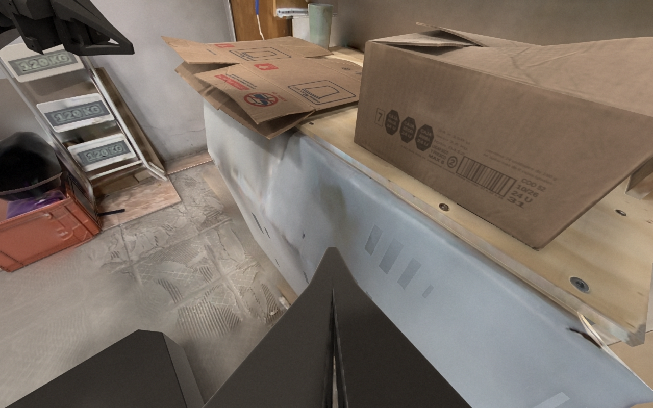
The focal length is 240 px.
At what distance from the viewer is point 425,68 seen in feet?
0.947

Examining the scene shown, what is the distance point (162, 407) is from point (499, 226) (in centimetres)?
98.7

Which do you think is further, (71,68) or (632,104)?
(71,68)

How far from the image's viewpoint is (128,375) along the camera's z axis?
745 mm

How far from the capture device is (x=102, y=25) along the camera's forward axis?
0.310 meters

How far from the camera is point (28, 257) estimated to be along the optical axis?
4.059 ft

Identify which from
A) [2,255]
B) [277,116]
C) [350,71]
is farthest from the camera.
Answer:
[2,255]

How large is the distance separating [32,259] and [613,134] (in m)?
2.114

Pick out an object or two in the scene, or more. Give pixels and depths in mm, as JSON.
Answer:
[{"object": "flattened brown box", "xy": [242, 71], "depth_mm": 605}, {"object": "folding stepladder", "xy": [14, 56], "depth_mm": 1106}, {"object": "pale green tumbler", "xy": [318, 33], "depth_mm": 857}, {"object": "brown cardboard box", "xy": [528, 137], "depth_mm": 242}, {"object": "black sack", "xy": [31, 169], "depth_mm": 1034}]

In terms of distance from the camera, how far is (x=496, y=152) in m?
0.270

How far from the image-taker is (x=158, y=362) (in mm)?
772

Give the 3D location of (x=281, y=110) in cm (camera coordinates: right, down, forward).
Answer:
(-8.6, -17.9, 45.4)

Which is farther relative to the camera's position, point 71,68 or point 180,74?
point 71,68

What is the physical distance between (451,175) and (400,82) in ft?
0.478

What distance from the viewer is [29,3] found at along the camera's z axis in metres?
0.269

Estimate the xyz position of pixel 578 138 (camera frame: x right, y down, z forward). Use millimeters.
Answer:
(229, -59, 216)

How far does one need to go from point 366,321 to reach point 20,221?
1.836 metres

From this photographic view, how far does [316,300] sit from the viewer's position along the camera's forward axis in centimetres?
6.5
